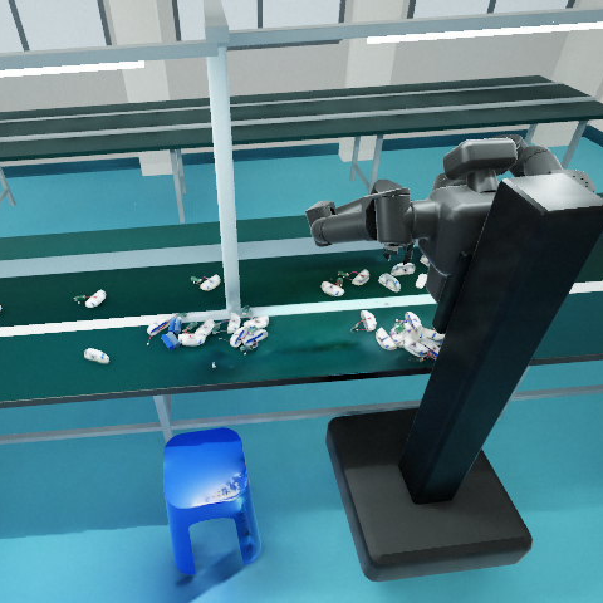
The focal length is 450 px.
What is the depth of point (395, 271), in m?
1.83
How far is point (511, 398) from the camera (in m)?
2.05
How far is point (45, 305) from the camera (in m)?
1.79
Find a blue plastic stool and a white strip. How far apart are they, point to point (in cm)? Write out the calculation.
Blue plastic stool: at (190, 466), depth ~ 153.4 cm
White strip: at (96, 325), depth ~ 169.1 cm
Gap in the image plane ~ 60.4 cm
Depth gap = 169.1 - 153.4 = 15.7 cm
Total distance = sqrt(gap in the image plane**2 + depth gap**2) = sqrt(60.4**2 + 15.7**2) = 62.4 cm
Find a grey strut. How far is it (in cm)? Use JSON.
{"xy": [219, 102], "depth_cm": 119.5}
